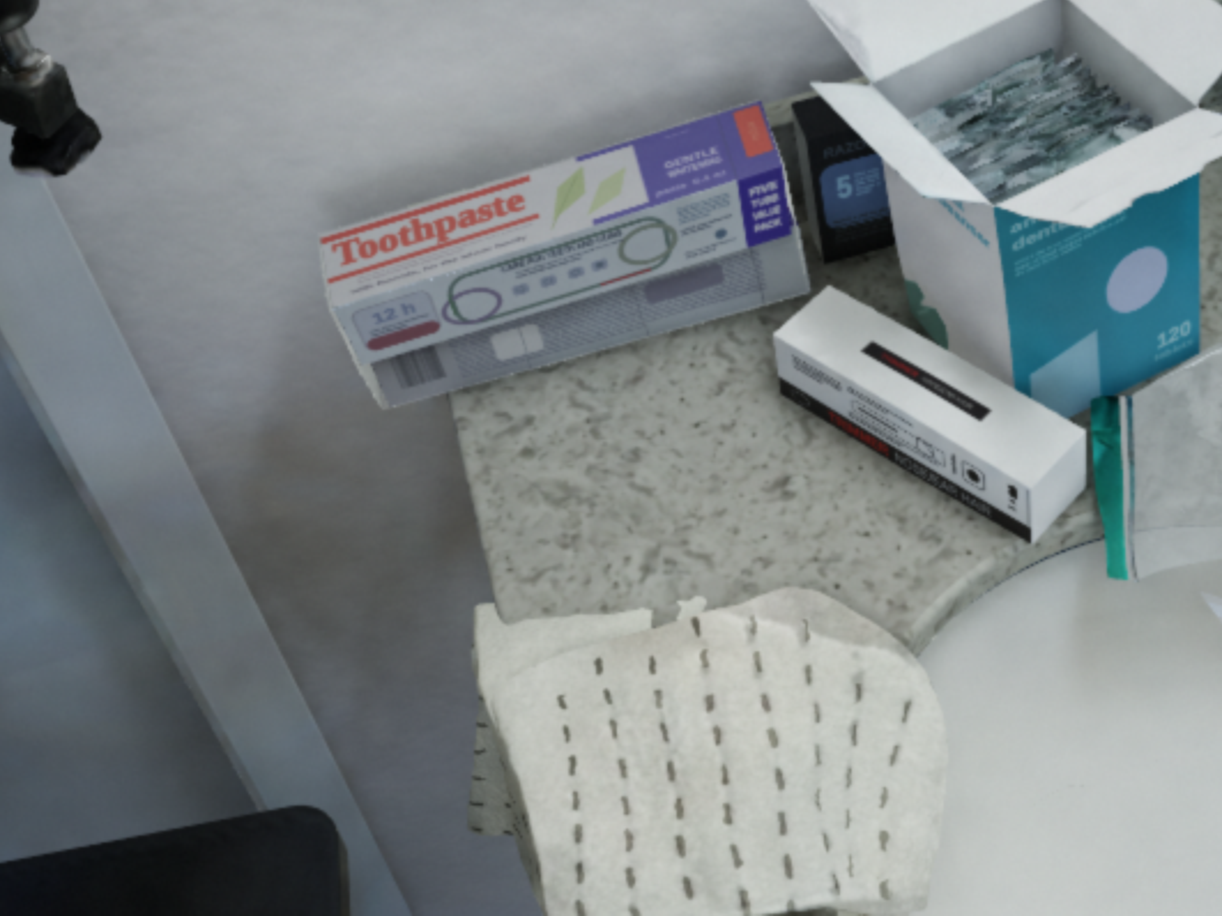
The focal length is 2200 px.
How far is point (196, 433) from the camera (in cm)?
118.4
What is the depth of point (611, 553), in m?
1.02
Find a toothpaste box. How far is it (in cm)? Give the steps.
Pixel: (613, 245)
Edges: (338, 327), (789, 194)
Size in pixels = √((789 - 338)² + (327 - 194)²) = 470 px
True size ≈ 22.3 cm
Depth = focal length · true size / size in pixels = 2200 · 22.3 / 470 = 104.4 cm
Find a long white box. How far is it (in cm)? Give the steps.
Pixel: (988, 447)
Edges: (782, 325), (1074, 497)
Size in pixels = √((1074 - 782)² + (497 - 325)²) = 339 px
True size ≈ 16.0 cm
Depth = focal length · true size / size in pixels = 2200 · 16.0 / 339 = 103.8 cm
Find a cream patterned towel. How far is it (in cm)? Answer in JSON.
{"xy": [831, 714], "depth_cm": 94.4}
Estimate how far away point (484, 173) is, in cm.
110.0
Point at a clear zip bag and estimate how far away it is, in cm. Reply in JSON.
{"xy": [1177, 484], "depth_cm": 99.2}
